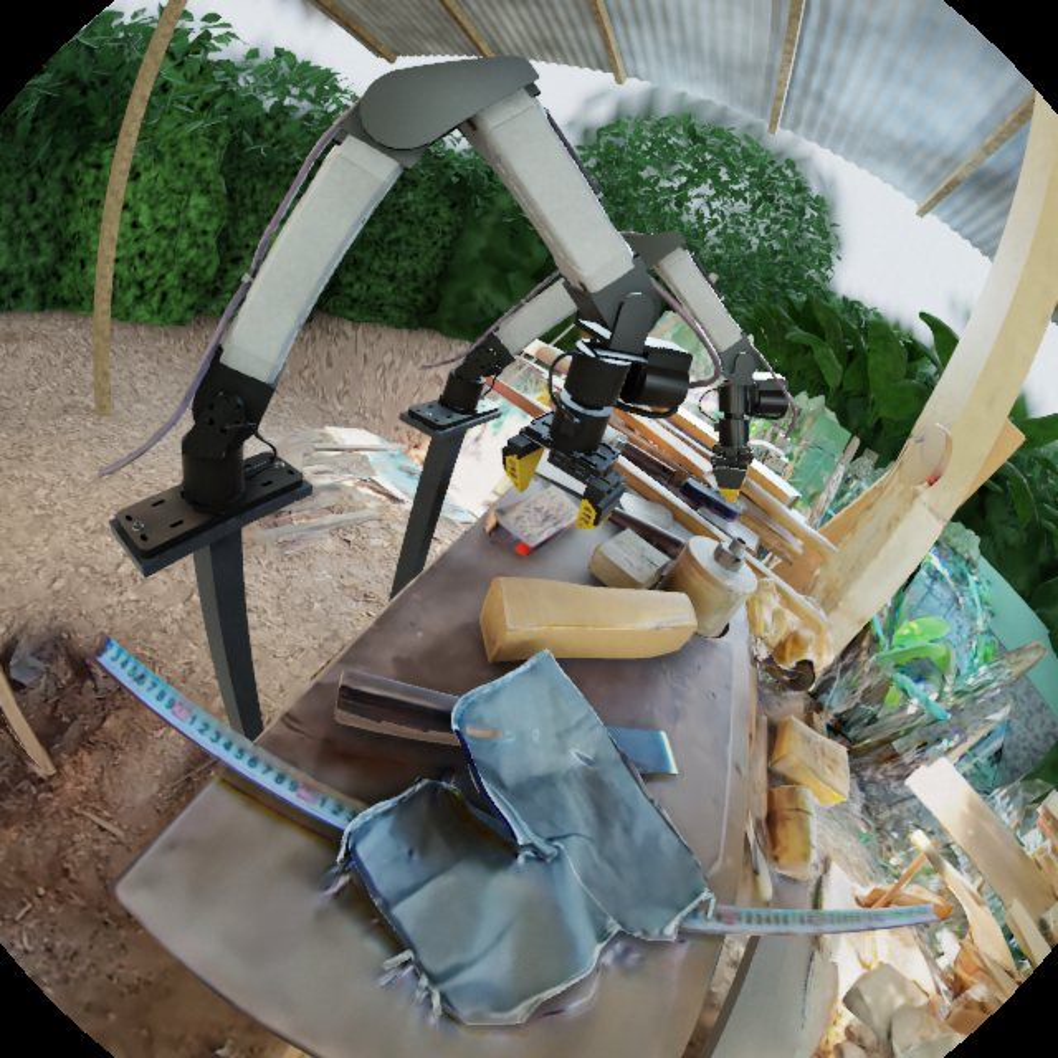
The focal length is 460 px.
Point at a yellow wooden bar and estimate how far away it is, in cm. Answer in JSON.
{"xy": [571, 622], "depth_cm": 37.0}
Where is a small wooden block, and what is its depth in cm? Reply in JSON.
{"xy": [640, 561], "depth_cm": 51.7}
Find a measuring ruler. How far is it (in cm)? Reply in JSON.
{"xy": [271, 777], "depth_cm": 22.1}
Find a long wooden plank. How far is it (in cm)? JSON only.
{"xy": [762, 501], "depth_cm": 79.9}
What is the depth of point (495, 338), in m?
0.665
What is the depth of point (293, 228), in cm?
25.2
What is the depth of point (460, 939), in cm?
17.9
